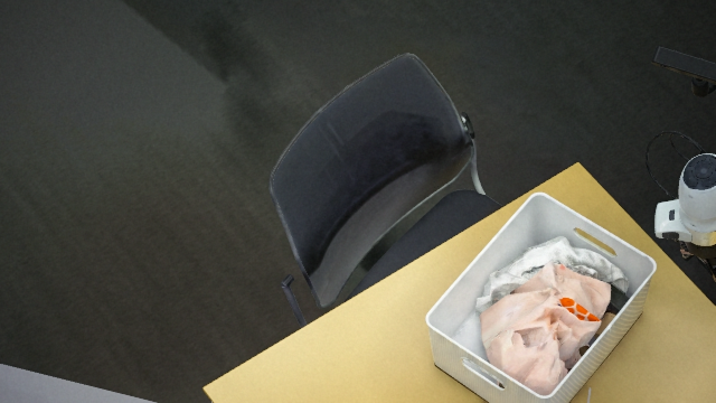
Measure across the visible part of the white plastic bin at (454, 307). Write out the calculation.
Physical size ≈ 40.4 cm
Opposite edges: (472, 392), (603, 228)
Size in pixels = √((603 − 472)² + (392 − 228)²) = 210 px
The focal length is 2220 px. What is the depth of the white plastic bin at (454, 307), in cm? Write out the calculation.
Distance = focal length × physical size / size in pixels = 2220 × 40.4 / 210 = 427.1 cm
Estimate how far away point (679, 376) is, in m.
4.227
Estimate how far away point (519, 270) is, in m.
4.274
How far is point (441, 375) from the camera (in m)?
4.237
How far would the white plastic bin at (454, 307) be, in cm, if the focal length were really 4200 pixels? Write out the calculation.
Distance = focal length × physical size / size in pixels = 4200 × 40.4 / 210 = 808.0 cm
